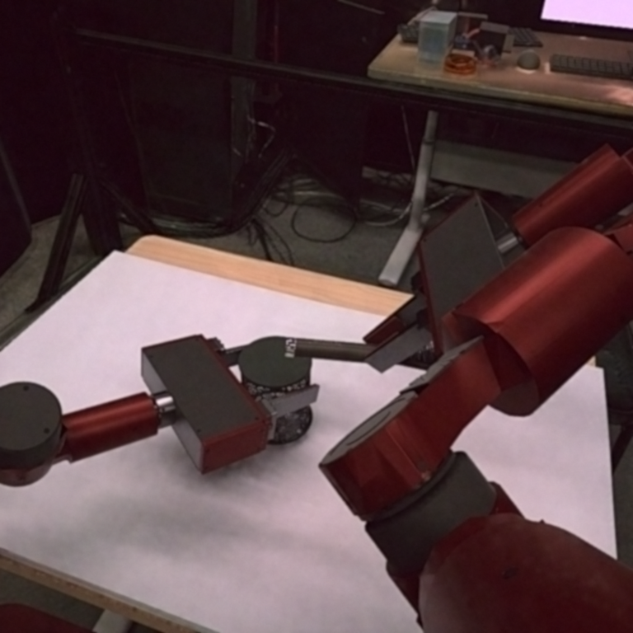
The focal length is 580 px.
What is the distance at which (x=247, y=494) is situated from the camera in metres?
0.64

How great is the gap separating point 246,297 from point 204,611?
1.578 feet

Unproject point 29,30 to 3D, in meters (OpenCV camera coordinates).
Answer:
(-0.854, -0.849, 1.713)

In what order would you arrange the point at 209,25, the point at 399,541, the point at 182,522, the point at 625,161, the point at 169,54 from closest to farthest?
the point at 399,541
the point at 625,161
the point at 182,522
the point at 169,54
the point at 209,25

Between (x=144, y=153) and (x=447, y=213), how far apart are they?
121.9cm

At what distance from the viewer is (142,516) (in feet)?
2.02

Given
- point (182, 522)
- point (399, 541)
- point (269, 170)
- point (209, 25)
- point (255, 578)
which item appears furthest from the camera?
point (269, 170)

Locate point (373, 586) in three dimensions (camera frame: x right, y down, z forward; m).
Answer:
(0.056, 0.266, 0.567)

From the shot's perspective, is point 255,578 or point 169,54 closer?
point 255,578

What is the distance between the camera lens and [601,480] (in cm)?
67.2

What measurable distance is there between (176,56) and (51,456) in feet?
4.35

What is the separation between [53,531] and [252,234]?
5.606ft

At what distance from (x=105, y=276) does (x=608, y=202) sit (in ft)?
2.50

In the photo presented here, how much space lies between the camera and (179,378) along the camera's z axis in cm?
60.7

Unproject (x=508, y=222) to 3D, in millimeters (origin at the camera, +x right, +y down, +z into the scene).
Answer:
(786, -384, 2361)

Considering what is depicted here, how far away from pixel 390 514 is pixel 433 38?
1.51 m

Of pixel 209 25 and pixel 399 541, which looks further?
pixel 209 25

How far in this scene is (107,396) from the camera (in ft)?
2.44

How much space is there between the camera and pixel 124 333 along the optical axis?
83.5cm

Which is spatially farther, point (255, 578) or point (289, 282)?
point (289, 282)

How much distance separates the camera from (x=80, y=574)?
1.847 feet

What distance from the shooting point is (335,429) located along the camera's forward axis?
0.71m

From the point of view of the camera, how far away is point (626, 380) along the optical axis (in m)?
1.11
